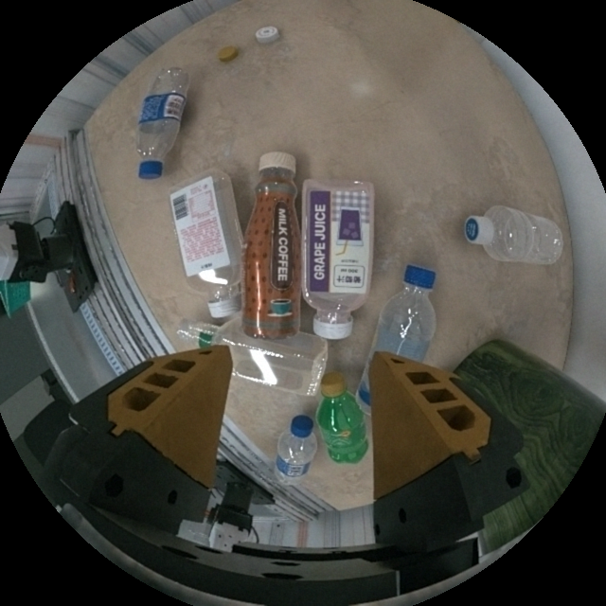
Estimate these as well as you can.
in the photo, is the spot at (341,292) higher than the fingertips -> Yes.
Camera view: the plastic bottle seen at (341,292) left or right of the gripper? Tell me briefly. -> Should be right.
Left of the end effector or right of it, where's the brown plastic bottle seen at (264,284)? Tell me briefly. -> Left.
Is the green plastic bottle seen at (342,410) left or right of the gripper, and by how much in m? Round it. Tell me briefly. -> 0.04m right, more or less.
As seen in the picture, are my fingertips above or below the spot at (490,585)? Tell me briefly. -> In the picture, the fingertips are above the spot at (490,585).
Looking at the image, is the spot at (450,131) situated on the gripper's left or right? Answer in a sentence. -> I'd say right.
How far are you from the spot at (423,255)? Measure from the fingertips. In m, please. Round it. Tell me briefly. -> 0.20m, roughly.
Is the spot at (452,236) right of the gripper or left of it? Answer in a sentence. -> For the spot at (452,236), it's right.
